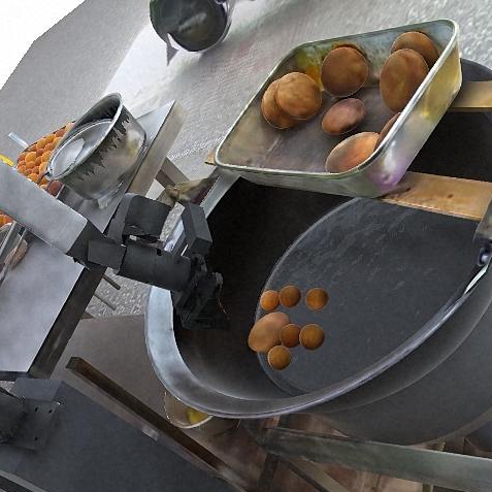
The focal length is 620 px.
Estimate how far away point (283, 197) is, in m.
1.146
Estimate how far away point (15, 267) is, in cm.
128.4
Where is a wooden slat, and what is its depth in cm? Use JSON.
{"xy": [453, 195], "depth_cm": 70.5}
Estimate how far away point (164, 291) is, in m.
1.070
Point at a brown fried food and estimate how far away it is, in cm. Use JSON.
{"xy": [294, 98], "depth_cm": 97.3}
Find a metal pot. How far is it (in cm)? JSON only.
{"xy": [84, 181], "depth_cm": 112.4}
